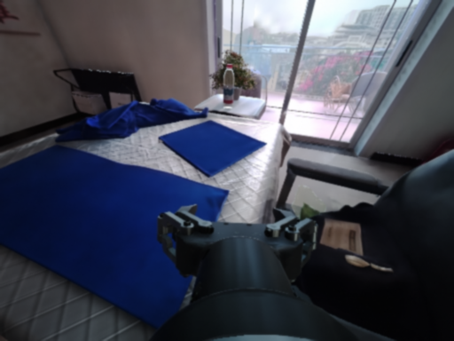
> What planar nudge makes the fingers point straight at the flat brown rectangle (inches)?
13.2 inches right, then 5.9 inches down
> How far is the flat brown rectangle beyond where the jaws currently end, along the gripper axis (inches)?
9.5 inches
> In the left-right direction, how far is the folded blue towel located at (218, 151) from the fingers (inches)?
1.9 inches left
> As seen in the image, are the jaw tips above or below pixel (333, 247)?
above
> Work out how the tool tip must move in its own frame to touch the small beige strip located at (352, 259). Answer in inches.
11.4 inches right, then 6.8 inches down, then 5.6 inches forward
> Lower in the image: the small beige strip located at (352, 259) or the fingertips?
the small beige strip located at (352, 259)
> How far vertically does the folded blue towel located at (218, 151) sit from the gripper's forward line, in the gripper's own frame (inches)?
3.8 inches up
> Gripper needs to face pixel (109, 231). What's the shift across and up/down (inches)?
10.1 inches left, then 3.2 inches down
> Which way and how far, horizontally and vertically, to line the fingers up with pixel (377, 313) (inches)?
12.8 inches right, then 10.9 inches down
